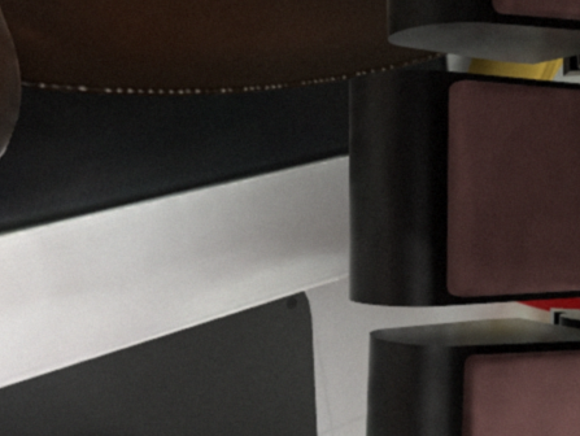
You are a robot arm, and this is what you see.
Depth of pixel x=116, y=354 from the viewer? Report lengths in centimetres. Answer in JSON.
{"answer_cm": 72.5}
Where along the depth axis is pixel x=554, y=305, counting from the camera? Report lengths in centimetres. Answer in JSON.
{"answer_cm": 130.9}
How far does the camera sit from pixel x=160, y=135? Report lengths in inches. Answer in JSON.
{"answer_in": 12.2}
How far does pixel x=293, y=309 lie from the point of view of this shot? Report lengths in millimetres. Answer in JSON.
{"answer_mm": 805}
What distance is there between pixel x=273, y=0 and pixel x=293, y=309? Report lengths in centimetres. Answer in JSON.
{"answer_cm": 65.5}
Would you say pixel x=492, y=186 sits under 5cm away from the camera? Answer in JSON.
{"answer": false}
